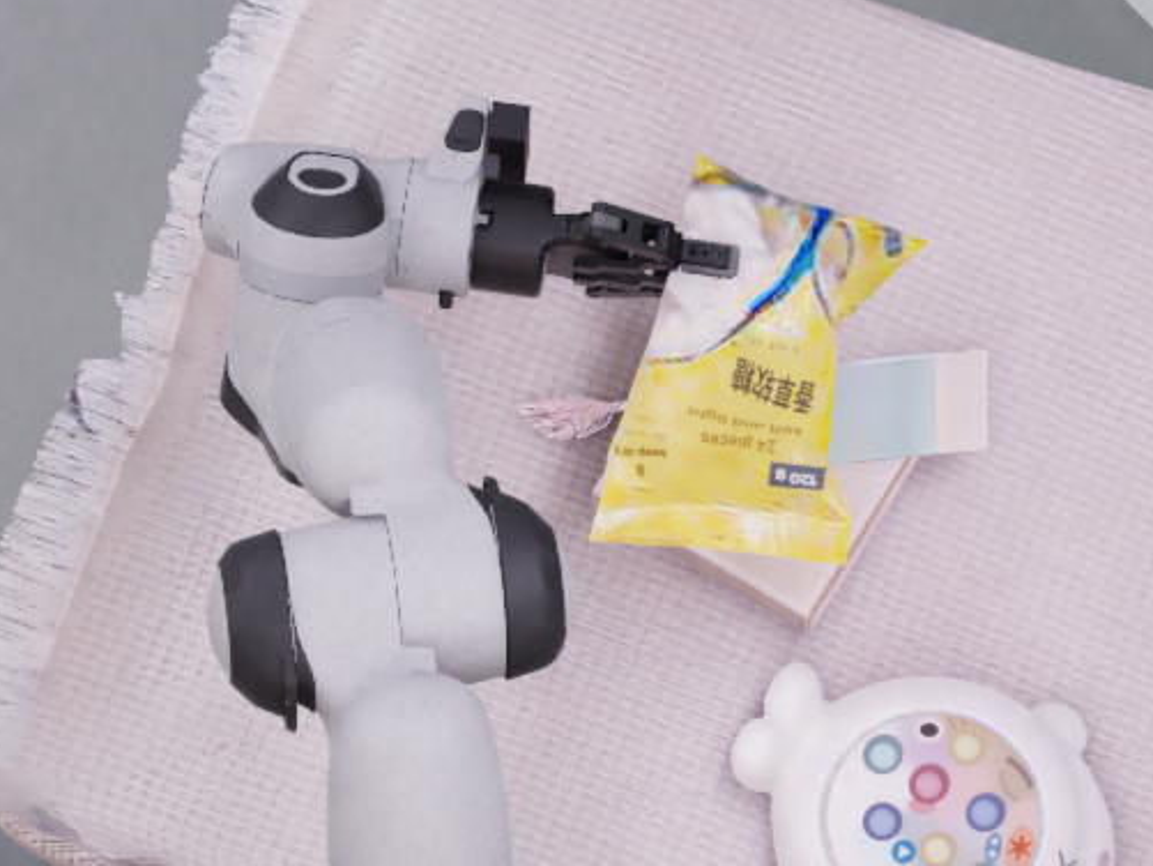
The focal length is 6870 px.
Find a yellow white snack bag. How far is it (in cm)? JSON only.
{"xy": [758, 390], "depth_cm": 449.4}
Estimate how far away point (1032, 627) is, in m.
4.599
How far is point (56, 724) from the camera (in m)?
4.600
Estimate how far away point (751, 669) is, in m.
4.596
